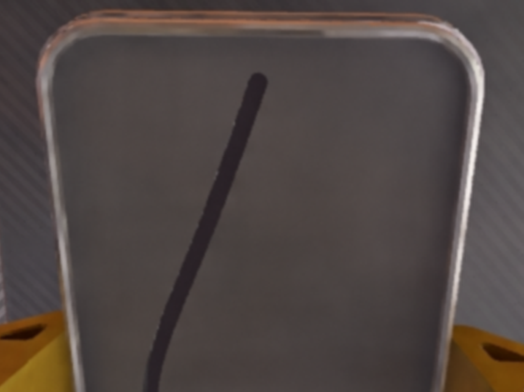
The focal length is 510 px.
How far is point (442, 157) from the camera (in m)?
0.072
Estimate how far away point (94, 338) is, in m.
0.082
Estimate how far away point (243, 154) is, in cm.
7.2
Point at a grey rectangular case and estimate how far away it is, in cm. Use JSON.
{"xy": [277, 153], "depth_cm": 7.2}
